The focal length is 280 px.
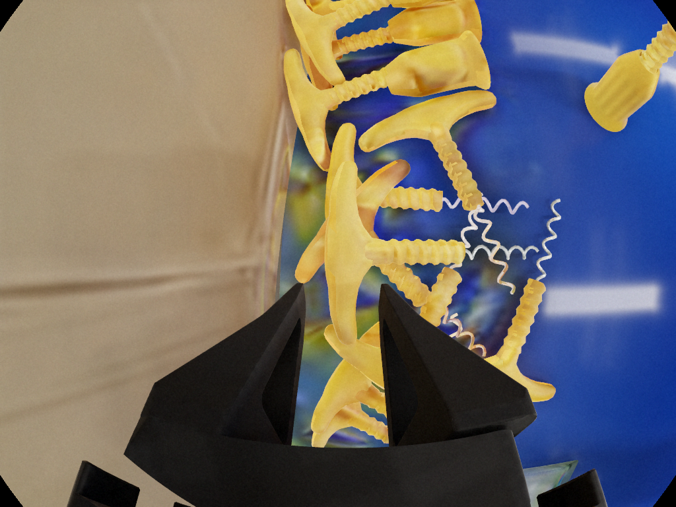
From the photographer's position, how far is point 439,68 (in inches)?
4.40

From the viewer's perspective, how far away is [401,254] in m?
0.116

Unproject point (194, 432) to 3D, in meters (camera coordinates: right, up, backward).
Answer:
(-0.024, -0.030, -0.036)

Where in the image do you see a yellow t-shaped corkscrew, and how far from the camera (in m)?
[356,252], 0.115 m

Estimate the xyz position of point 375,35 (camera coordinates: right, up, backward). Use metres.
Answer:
(0.022, 0.127, -0.127)

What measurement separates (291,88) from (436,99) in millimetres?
82

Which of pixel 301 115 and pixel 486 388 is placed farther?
pixel 301 115

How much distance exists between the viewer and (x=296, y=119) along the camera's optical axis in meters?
0.148

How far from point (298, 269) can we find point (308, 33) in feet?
0.446

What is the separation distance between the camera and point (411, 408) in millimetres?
85

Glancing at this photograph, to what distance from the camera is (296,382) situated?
96mm

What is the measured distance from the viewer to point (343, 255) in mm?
116

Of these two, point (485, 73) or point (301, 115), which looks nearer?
point (485, 73)

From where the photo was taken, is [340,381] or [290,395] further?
[340,381]

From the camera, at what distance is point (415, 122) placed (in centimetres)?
12.8

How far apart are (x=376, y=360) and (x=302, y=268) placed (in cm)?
5.9

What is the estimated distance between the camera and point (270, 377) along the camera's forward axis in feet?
0.304

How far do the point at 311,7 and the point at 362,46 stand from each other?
0.055 meters
